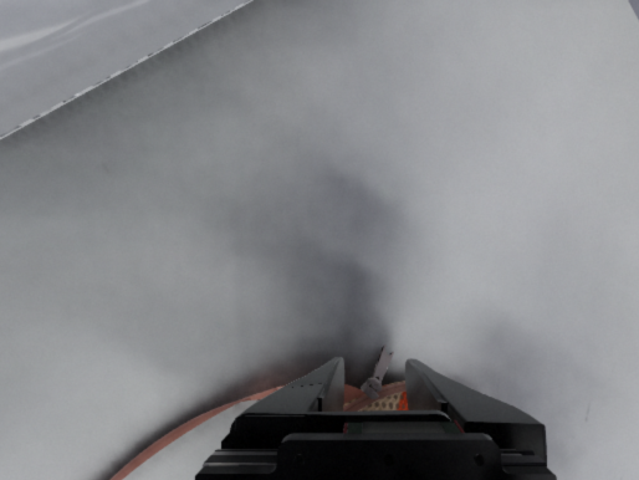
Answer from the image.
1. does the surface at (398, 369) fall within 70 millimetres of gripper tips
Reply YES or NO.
YES
